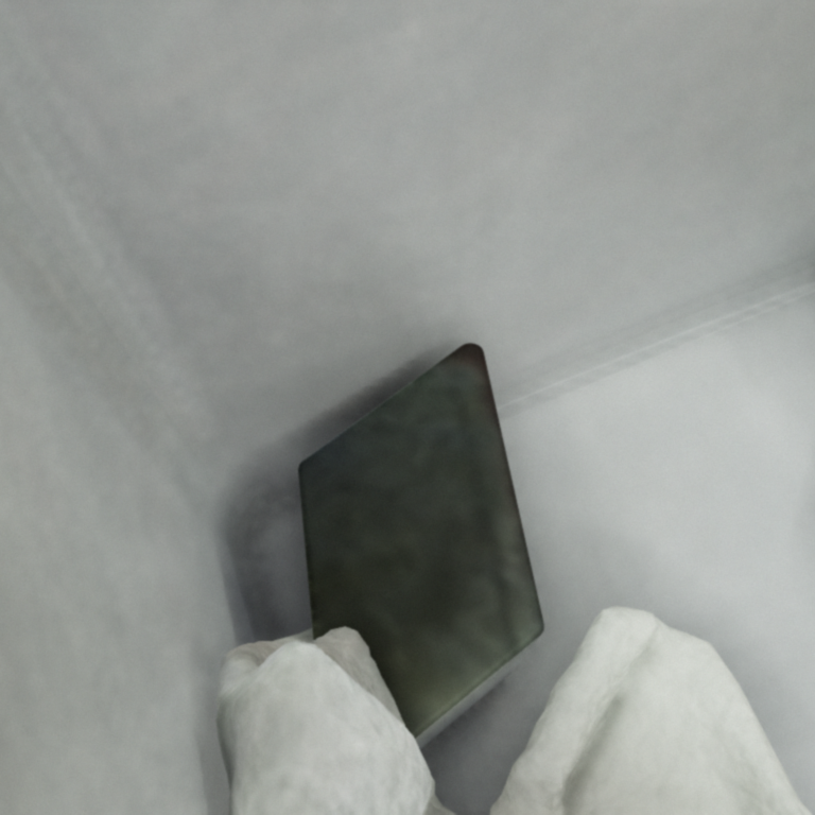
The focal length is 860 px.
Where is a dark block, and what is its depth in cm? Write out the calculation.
Pixel: (448, 504)
Opposite edges: (378, 405), (449, 724)
Span in the image = sqrt((449 - 378)**2 + (724 - 405)**2) = 327 px
Real span ~ 5.3 cm
Depth = focal length * real span / span in the image = 860 * 5.3 / 327 = 13.9 cm
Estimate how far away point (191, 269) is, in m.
0.125
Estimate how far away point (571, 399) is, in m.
0.195
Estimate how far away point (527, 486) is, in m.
0.184
